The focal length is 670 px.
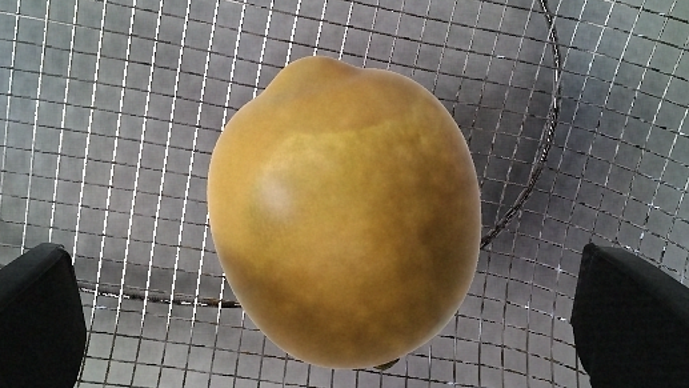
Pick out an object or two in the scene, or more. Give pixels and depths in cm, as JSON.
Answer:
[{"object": "yellow lemon", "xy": [315, 255], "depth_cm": 11.6}]

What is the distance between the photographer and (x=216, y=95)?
17.5 cm

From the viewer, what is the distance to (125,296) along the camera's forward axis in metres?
0.172

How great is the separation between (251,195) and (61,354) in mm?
43

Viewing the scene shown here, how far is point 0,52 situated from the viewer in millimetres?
165

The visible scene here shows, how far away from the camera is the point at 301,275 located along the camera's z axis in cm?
11.8

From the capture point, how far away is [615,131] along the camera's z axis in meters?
0.194

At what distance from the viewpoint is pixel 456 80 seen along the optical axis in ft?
0.602

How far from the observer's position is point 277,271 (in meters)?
0.120

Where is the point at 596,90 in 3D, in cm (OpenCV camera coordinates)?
(7.0, -2.9, 19.0)

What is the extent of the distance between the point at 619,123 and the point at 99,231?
0.486 ft

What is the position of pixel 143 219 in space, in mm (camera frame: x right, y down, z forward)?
(-54, 7, 180)

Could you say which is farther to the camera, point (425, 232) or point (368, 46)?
point (368, 46)

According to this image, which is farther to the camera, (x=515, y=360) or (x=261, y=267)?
(x=515, y=360)

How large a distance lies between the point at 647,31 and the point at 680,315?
0.116m

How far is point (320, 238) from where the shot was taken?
0.115 m

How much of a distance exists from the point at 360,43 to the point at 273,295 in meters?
0.082

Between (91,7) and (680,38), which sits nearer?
(91,7)
